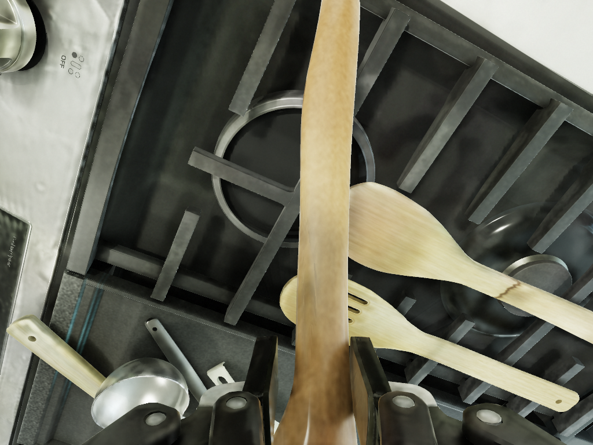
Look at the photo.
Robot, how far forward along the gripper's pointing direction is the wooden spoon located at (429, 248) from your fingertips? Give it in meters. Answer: Around 0.147 m forward.
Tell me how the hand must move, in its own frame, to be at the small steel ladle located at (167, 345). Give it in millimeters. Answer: Move 113 mm left, 84 mm down and 187 mm forward.
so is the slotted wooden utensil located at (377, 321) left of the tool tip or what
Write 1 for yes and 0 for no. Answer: 0
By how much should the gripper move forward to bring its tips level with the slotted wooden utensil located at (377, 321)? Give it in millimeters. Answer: About 177 mm.
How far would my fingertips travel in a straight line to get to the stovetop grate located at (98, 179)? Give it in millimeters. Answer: My estimate: 196 mm.
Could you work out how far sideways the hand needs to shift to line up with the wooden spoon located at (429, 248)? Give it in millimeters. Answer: Close to 88 mm right.
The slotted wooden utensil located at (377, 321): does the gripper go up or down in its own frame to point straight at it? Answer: Move down.
